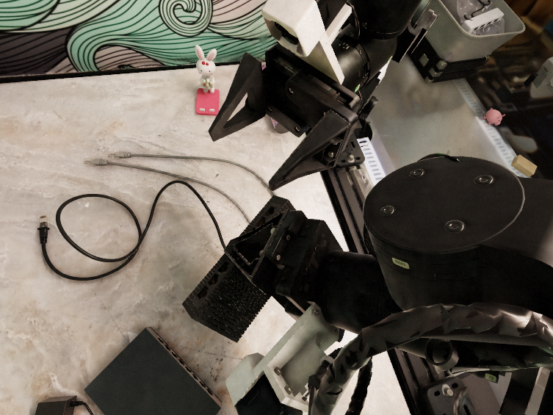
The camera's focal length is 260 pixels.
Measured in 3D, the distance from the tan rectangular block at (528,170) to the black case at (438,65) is 34.1 centimeters.
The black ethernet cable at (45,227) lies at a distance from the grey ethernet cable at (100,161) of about 14.5 centimeters.
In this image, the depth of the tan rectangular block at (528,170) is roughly 62.1 centimeters.
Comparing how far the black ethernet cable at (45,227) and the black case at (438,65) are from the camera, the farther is the black case.
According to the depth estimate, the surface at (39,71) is 59.8 centimeters from the camera.
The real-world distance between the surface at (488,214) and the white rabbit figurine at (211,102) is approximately 58.3 centimeters.
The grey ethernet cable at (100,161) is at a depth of 48.5 centimeters.
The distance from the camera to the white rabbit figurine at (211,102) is 57.4 centimeters.
